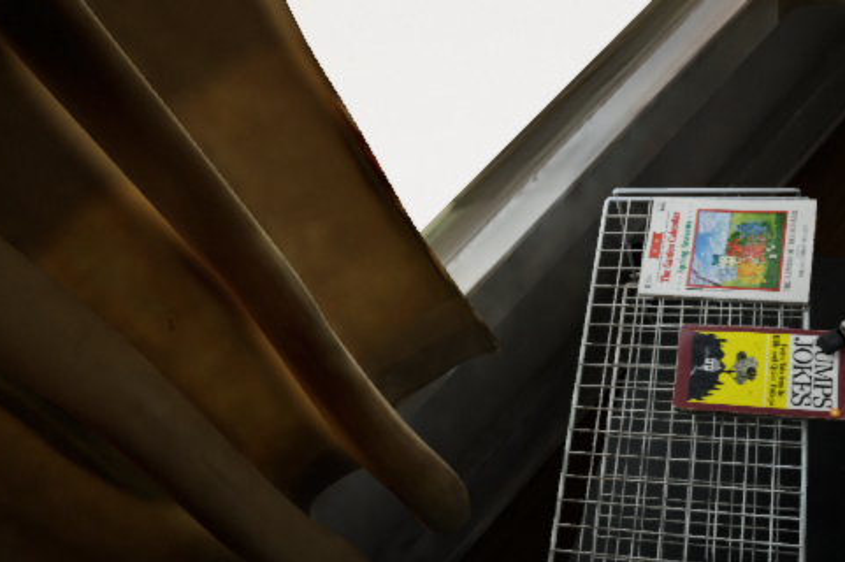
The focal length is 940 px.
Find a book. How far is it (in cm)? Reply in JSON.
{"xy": [701, 267], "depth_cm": 108.9}
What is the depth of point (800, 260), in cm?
105.8
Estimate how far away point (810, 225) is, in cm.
107.6
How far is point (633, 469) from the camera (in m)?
1.39
